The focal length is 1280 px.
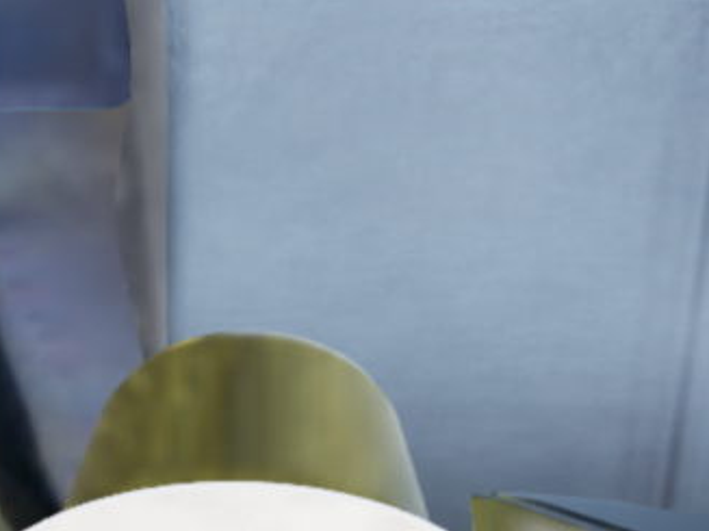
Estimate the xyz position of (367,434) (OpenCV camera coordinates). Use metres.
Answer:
(0.001, 0.014, 0.108)

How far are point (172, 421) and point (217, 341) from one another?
0.011m

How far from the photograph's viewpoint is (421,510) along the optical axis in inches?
4.25

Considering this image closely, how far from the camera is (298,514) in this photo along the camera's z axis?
91 millimetres

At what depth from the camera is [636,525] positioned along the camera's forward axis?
0.249 feet

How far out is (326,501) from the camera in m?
0.090

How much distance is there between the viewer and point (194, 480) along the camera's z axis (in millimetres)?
96

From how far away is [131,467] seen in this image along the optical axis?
0.333 feet

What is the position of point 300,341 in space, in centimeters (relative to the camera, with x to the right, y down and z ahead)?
(-0.5, 0.7, 11.4)

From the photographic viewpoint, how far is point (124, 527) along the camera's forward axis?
92 mm

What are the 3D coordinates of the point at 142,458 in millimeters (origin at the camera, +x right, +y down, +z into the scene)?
(-17, 15, 102)

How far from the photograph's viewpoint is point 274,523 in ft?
0.302

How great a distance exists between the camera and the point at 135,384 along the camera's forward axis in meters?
0.112
